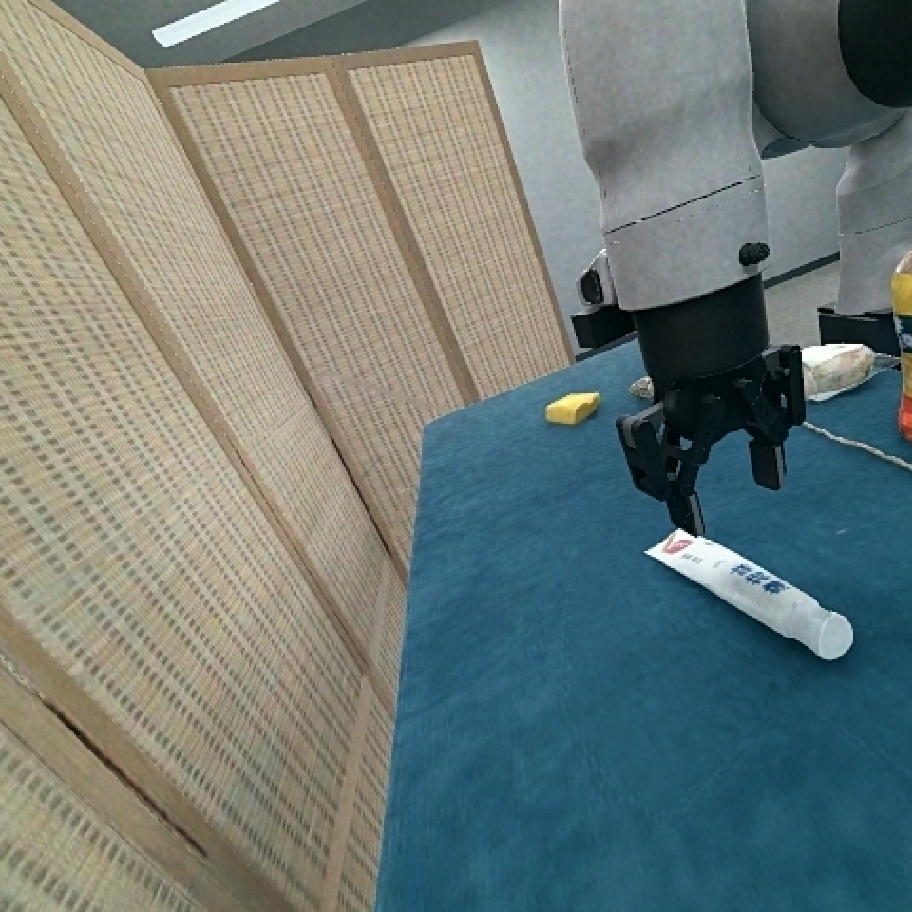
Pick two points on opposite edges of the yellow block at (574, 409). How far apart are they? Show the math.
True span ≈ 9.8 cm
Opposite edges: (547, 413), (596, 406)
Apparent span = √((596 − 547)² + (413 − 406)²) = 49 px
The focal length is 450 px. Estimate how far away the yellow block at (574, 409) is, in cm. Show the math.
Depth = focal length × true span / apparent span = 450 × 9.8 / 49 = 90.0 cm
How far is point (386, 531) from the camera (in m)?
1.499
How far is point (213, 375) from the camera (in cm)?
84.8
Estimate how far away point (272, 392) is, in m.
1.079
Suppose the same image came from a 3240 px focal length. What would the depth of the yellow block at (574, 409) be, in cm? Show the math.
Depth = focal length × true span / apparent span = 3240 × 9.8 / 49 = 648.0 cm
